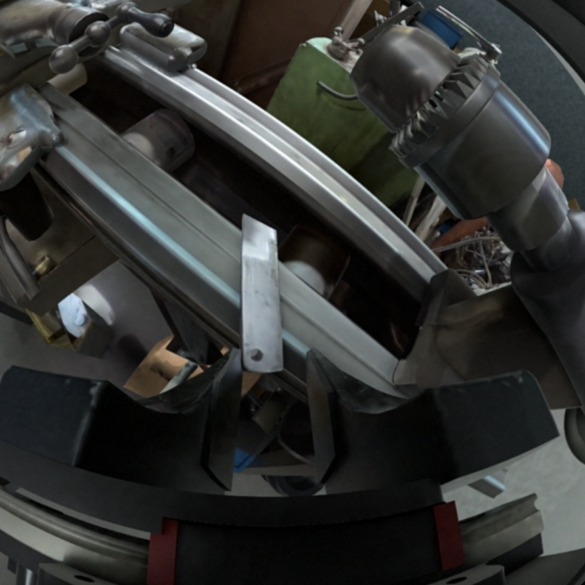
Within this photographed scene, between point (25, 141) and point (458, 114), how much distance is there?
22.2cm

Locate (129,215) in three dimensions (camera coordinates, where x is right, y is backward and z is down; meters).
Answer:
(-0.089, -0.141, -0.042)

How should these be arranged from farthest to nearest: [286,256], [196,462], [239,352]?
[286,256] → [239,352] → [196,462]

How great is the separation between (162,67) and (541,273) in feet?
0.946

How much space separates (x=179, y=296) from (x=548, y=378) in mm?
243

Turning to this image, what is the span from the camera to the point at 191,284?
5.97 inches

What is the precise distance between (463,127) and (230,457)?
0.452 feet

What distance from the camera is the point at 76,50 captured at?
7.9cm

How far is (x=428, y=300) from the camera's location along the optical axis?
19.8 cm

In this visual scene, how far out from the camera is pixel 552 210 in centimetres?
7.3

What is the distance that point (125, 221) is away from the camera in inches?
5.63

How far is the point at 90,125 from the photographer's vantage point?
0.146m

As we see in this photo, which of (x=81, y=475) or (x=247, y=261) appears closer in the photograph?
(x=81, y=475)

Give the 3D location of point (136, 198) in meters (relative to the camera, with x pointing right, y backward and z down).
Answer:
(-0.091, -0.150, -0.054)

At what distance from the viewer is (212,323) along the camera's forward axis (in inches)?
7.75

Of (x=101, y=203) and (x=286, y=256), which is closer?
(x=101, y=203)

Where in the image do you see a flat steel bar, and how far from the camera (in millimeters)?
(258, 267), 161 millimeters

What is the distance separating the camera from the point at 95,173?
141 millimetres
